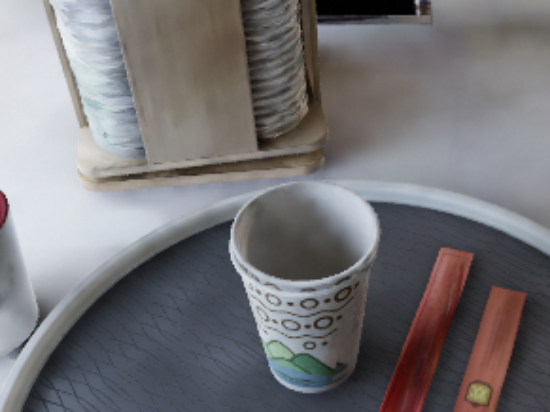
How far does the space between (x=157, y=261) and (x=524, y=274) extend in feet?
0.908

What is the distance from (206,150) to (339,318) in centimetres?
27.3

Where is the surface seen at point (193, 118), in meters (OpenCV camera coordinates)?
(-0.066, -0.072, 0.715)

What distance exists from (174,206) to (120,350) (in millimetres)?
175

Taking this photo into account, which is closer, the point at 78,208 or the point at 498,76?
the point at 78,208

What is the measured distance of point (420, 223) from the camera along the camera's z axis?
0.676 m

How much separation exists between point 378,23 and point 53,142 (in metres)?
0.370

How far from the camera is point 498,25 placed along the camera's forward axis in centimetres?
92.9

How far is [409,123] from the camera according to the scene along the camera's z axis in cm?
81.1

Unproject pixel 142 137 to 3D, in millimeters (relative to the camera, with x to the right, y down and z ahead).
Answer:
(-108, -57, 724)

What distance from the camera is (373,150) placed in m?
0.786

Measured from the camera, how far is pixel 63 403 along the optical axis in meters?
0.579

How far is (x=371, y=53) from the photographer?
905mm

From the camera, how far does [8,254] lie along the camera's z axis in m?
0.601

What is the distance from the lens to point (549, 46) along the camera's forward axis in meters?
0.892

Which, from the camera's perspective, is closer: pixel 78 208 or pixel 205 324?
pixel 205 324

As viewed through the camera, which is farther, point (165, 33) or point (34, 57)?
point (34, 57)
